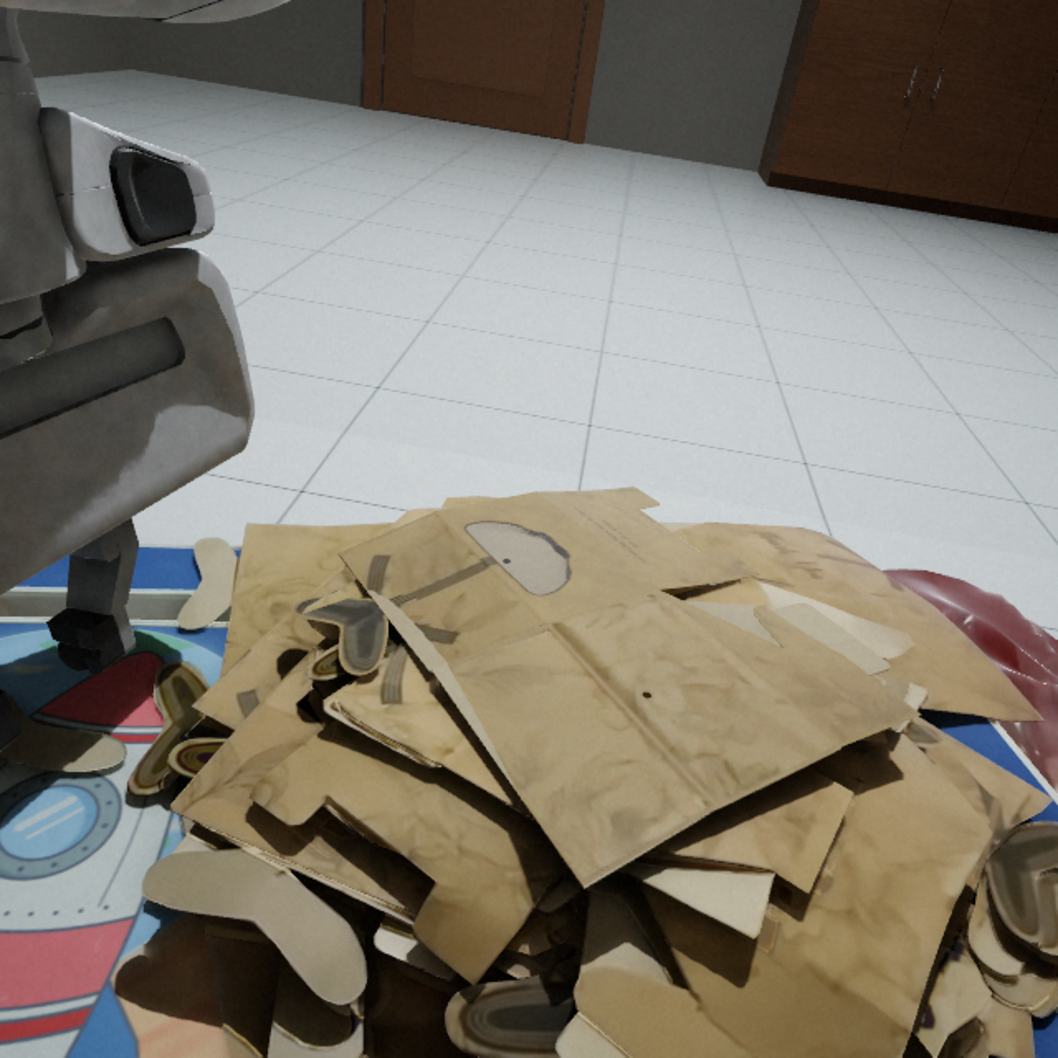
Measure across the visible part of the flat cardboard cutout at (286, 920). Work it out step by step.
Actual size ~ 5.9 cm
Endpoints: (169, 854), (366, 966)
Size in pixels = sqrt((366 - 169)**2 + (966 - 854)**2) = 227 px
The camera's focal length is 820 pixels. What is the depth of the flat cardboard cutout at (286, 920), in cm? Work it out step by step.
Depth = focal length * actual size / size in pixels = 820 * 5.9 / 227 = 21.3 cm
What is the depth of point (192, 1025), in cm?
20.1
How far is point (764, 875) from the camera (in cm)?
20.3
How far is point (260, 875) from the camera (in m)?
0.21
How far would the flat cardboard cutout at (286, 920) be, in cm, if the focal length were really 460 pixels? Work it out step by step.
Depth = focal length * actual size / size in pixels = 460 * 5.9 / 227 = 12.0 cm
